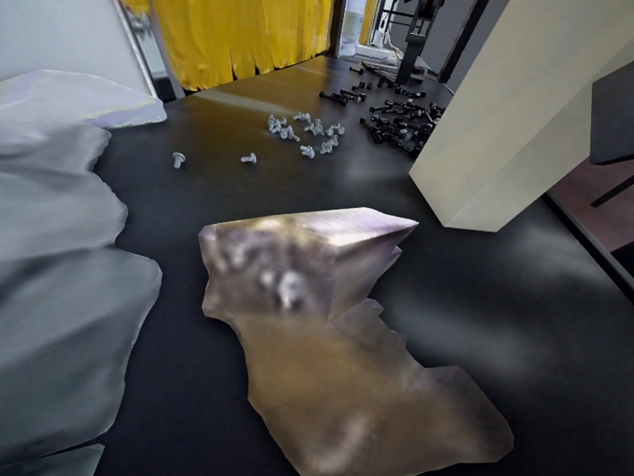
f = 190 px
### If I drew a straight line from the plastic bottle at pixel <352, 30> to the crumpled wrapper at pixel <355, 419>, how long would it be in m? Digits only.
1.007

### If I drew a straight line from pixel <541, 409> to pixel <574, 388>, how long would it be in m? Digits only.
0.021

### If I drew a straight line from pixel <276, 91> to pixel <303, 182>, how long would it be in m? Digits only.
0.241

